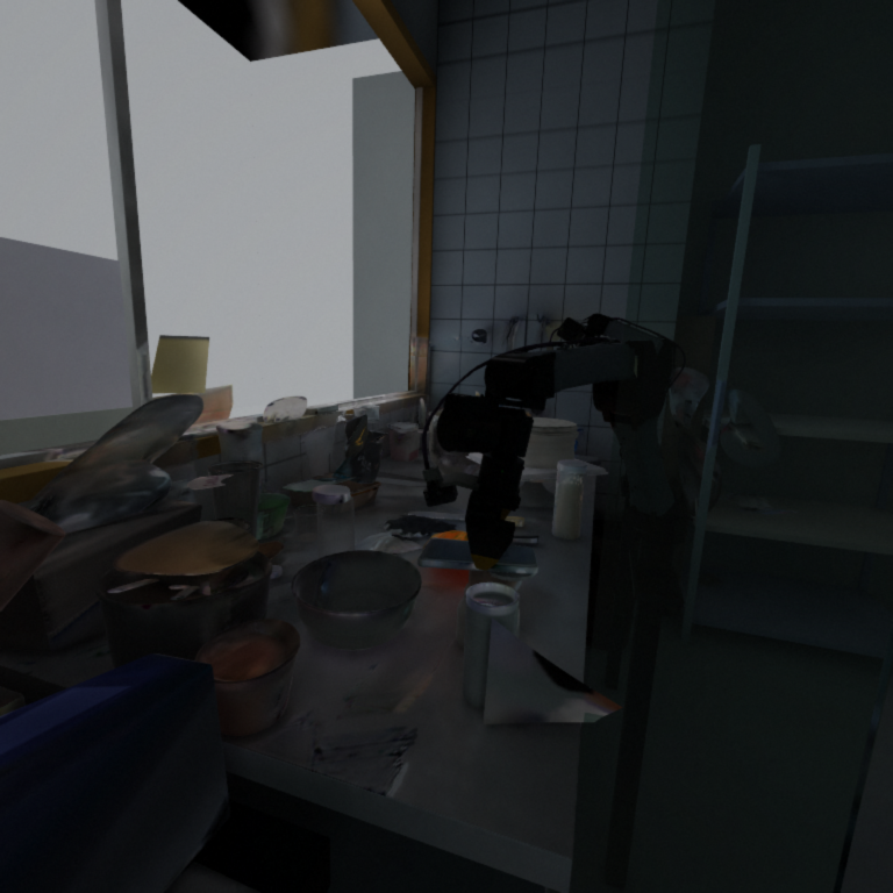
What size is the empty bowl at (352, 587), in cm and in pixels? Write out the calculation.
Physical size ≈ 17.6 cm
Edges: (299, 615), (422, 582)
Apparent size = √((422 − 299)² + (615 − 582)²) = 127 px
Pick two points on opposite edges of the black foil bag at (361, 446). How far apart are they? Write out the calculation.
Physical size ≈ 14.9 cm
Edges: (353, 482), (367, 425)
Apparent size = √((367 − 353)² + (482 − 425)²) = 59 px
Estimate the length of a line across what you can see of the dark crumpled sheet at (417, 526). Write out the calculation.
Physical size ≈ 17.5 cm
Edges: (383, 526), (456, 526)
Apparent size = 456 − 383 = 73 px
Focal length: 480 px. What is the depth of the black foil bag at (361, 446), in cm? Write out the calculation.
Distance from the camera = focal length × physical size / apparent size = 480 × 14.9 / 59 = 121.2 cm
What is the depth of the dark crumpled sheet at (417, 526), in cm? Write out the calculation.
Distance from the camera = focal length × physical size / apparent size = 480 × 17.5 / 73 = 115.1 cm
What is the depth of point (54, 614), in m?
0.634
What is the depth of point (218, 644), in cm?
55.5
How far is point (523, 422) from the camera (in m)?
0.611
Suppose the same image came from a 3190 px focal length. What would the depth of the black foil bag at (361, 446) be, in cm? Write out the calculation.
Distance from the camera = focal length × physical size / apparent size = 3190 × 14.9 / 59 = 805.6 cm
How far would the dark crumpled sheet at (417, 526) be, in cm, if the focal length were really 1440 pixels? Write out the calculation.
Distance from the camera = focal length × physical size / apparent size = 1440 × 17.5 / 73 = 345.2 cm
